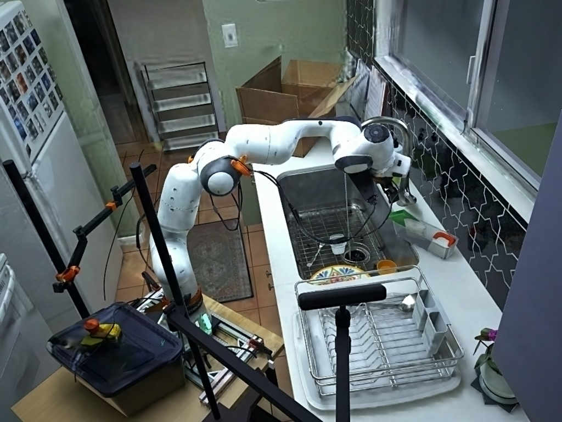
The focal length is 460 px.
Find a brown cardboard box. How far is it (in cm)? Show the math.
Pixel: (259, 107)
Edges: (237, 95), (356, 79)
Apparent size = sqrt((356 - 237)^2 + (95 - 79)^2) = 120 px
Real size ≈ 59.2 cm
Depth = focal length * real size / apparent size = 460 * 59.2 / 120 = 226.9 cm
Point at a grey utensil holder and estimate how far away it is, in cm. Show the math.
Pixel: (429, 313)
Edges: (419, 290), (441, 343)
Apparent size = sqrt((441 - 419)^2 + (343 - 290)^2) = 57 px
Real size ≈ 15.5 cm
Depth = focal length * real size / apparent size = 460 * 15.5 / 57 = 125.1 cm
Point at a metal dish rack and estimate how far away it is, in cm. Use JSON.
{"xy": [458, 355], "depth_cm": 113.2}
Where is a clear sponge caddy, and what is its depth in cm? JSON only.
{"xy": [430, 229], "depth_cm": 159.8}
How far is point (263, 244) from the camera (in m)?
3.08
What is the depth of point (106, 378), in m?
1.30
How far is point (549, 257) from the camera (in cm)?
55.9
